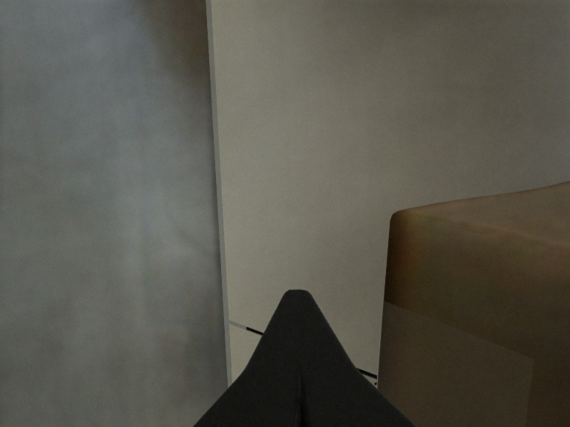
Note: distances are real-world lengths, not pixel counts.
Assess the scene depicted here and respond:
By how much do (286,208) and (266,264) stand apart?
1.85 inches

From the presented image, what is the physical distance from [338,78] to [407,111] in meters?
0.052

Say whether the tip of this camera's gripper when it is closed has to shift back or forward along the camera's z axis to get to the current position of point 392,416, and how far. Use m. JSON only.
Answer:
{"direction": "back", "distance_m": 0.050}

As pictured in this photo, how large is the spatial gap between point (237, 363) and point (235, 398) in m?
0.387

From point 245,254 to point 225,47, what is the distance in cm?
14.7

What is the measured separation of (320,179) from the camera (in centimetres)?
35.3

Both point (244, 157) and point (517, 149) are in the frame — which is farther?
point (244, 157)

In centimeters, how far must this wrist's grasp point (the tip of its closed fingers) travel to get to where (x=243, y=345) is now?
33.2

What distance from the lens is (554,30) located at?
0.239 m

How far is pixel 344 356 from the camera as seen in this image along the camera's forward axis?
83mm

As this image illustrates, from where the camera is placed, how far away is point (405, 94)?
0.298 m

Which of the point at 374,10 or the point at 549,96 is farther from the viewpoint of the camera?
the point at 374,10

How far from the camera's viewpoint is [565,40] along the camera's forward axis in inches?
9.27

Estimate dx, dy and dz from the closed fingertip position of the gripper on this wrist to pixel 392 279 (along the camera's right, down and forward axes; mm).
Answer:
(21, -5, 14)

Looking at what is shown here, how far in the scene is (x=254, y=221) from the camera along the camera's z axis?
1.338 ft

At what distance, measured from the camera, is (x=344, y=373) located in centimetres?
7.7

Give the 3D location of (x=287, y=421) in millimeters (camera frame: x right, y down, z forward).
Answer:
(0, 24, 66)

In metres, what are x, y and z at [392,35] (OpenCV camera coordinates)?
(0.055, -0.091, 0.299)

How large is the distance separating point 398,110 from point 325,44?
66 millimetres

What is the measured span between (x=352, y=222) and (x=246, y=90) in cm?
12.5

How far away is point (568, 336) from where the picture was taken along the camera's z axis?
10.2 centimetres

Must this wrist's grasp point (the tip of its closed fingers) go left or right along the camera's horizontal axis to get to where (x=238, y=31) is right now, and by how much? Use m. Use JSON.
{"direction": "left", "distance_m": 0.034}

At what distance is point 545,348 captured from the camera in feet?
0.345

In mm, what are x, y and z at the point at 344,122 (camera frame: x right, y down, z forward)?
(34, -52, 332)

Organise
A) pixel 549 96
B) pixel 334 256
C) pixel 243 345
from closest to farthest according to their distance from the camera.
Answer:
1. pixel 549 96
2. pixel 334 256
3. pixel 243 345

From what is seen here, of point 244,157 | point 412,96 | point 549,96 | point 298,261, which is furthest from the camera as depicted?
point 244,157

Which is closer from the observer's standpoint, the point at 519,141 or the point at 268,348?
the point at 268,348
